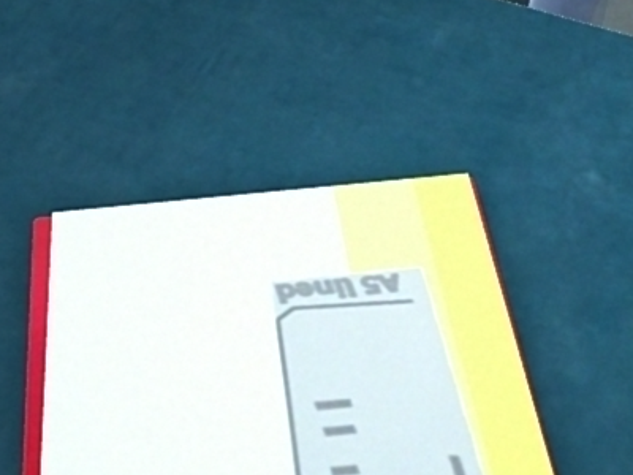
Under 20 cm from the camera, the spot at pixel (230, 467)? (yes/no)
no

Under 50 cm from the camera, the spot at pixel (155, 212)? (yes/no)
yes

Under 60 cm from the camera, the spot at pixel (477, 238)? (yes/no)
yes

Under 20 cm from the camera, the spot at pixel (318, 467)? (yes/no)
no

